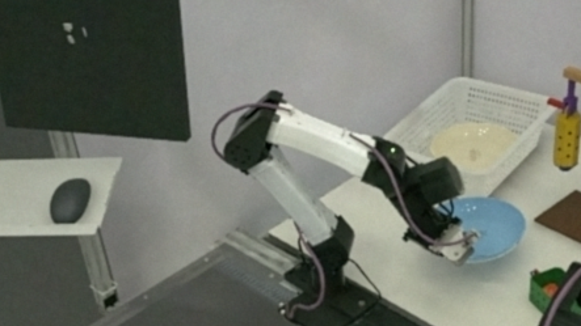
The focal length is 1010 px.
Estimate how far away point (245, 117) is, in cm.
177.0
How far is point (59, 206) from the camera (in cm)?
160.2
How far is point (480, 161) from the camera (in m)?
2.26
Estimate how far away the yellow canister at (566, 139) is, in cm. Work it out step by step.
Actual size ≈ 10.1 cm
Opposite edges: (564, 166), (569, 116)
Apparent size = √((569 - 564)² + (166 - 116)²) = 50 px
Depth = focal length × actual size / apparent size = 1010 × 10.1 / 50 = 204.0 cm
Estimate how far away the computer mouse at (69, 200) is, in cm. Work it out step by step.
Actual size ≈ 6.1 cm
Opposite edges: (49, 200), (88, 200)
Apparent size = 88 - 49 = 39 px
Depth = focal length × actual size / apparent size = 1010 × 6.1 / 39 = 158.0 cm
